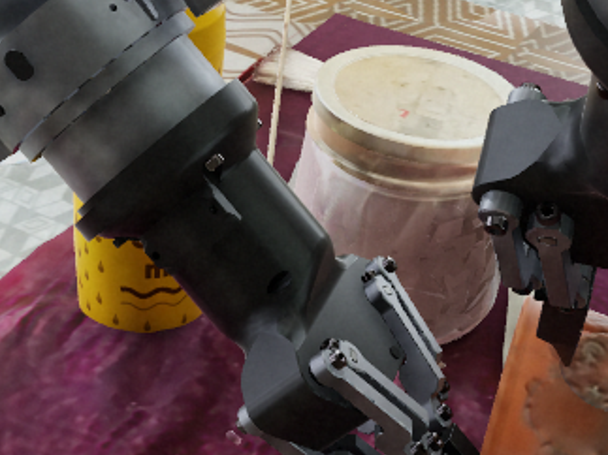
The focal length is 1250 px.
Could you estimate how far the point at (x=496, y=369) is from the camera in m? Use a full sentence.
From where the picture was taken, the point at (x=496, y=369) is about 0.607m away.

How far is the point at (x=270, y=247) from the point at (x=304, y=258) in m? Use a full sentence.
The direct distance between the point at (x=270, y=247) and the point at (x=304, y=258) works out to 0.012m.

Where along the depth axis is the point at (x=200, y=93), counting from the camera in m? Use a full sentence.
The point at (x=200, y=93) lies at roughly 0.391m from the camera.

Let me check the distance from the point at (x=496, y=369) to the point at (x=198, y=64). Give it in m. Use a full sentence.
A straight line from the point at (x=496, y=369) to the point at (x=198, y=64) would be 0.272m long.

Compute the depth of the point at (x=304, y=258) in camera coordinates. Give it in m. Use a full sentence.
The camera sees the point at (x=304, y=258) at a depth of 0.398m.

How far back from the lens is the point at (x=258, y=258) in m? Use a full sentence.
In camera coordinates, the point at (x=258, y=258) has a depth of 0.394m.

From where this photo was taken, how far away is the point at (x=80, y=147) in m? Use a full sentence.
The distance between the camera and the point at (x=80, y=147) comes out to 0.386m.

